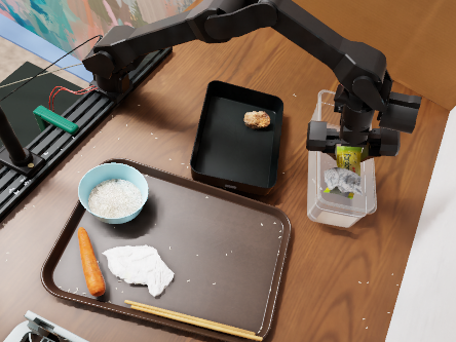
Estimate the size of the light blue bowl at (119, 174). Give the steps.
Actual span ≈ 12.4 cm
Endpoints: (85, 173), (141, 210)
Span in the image = √((141 - 85)² + (210 - 173)²) = 67 px
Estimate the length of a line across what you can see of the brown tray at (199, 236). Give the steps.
Actual span ≈ 41.3 cm
Endpoints: (66, 221), (281, 278)
Span in the image = √((281 - 66)² + (278 - 221)²) = 222 px
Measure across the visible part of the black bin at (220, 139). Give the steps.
Actual span ≈ 18.7 cm
Endpoints: (197, 128), (279, 147)
Span in the image = √((279 - 197)² + (147 - 128)²) = 84 px
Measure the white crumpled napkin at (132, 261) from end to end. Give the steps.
Actual span ≈ 12.6 cm
Endpoints: (108, 249), (171, 280)
Span in the image = √((171 - 108)² + (280 - 249)²) = 70 px
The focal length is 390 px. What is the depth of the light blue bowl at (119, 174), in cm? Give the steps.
Depth = focal length × actual span / span in the image = 390 × 12.4 / 67 = 72.2 cm
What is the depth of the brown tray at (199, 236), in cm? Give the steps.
Depth = focal length × actual span / span in the image = 390 × 41.3 / 222 = 72.6 cm
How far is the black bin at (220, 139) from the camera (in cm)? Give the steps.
Depth = focal length × actual span / span in the image = 390 × 18.7 / 84 = 86.8 cm
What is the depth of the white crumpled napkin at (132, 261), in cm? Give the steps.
Depth = focal length × actual span / span in the image = 390 × 12.6 / 70 = 70.2 cm
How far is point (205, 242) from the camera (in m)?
0.782
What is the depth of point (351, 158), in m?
0.880
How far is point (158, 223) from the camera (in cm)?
77.2
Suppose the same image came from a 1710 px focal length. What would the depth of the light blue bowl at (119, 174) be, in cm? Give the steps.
Depth = focal length × actual span / span in the image = 1710 × 12.4 / 67 = 316.5 cm
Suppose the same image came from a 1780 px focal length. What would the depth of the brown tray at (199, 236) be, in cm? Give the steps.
Depth = focal length × actual span / span in the image = 1780 × 41.3 / 222 = 331.1 cm
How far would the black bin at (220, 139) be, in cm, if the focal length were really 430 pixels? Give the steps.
Depth = focal length × actual span / span in the image = 430 × 18.7 / 84 = 95.7 cm
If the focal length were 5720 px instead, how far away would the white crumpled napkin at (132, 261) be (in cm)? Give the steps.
Depth = focal length × actual span / span in the image = 5720 × 12.6 / 70 = 1029.6 cm
